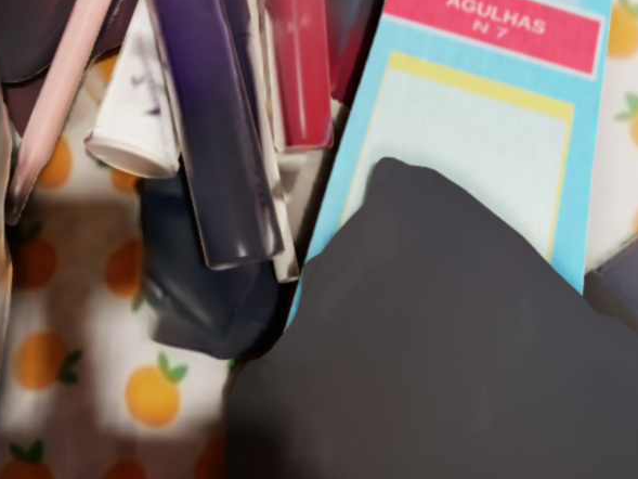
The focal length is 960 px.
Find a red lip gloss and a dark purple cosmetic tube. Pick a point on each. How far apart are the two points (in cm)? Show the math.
Red lip gloss: at (286, 29), depth ≈ 26.5 cm
Dark purple cosmetic tube: at (233, 203), depth ≈ 26.1 cm
Gap in the image plane ≈ 5.1 cm
Depth gap = 26.5 - 26.1 = 0.4 cm
Straight-line distance = √(gap in the image plane² + depth gap²) = √(5.1² + 0.4²) = 5.1 cm
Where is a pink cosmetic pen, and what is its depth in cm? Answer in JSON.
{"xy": [54, 94], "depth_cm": 28.7}
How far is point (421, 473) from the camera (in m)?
0.24
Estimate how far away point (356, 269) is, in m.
0.25
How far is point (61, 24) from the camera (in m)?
0.29
